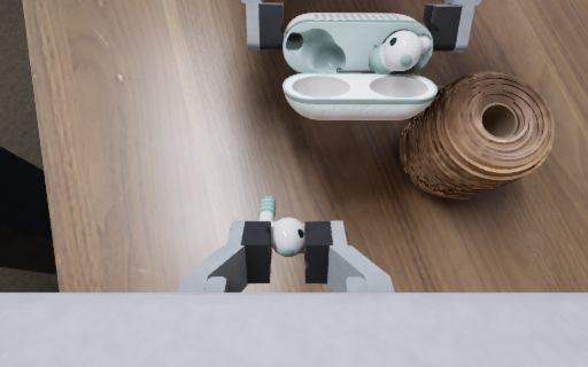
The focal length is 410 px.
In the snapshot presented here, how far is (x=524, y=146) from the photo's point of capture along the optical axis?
0.707 ft

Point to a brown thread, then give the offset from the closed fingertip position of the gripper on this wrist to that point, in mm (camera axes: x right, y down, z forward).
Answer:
[440,148], offset (83, -39, 66)

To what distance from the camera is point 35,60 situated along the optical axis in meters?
0.320

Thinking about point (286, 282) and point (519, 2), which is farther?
point (519, 2)

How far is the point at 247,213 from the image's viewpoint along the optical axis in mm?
288

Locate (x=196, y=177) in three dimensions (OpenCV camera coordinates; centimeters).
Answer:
(-6.9, -0.5, 29.5)

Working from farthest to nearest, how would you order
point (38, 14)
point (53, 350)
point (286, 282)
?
1. point (38, 14)
2. point (286, 282)
3. point (53, 350)

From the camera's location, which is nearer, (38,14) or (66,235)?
(66,235)

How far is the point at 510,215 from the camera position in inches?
11.46

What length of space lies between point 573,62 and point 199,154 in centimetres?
30.2

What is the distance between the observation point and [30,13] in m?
0.333

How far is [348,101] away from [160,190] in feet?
0.599

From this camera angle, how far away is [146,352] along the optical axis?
0.093m

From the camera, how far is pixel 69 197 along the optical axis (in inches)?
11.40

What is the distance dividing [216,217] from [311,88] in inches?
5.72

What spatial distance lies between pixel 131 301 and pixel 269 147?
20.5 cm

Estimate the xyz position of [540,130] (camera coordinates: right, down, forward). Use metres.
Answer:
(0.130, -0.028, 0.217)

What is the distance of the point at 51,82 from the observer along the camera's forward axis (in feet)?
1.034
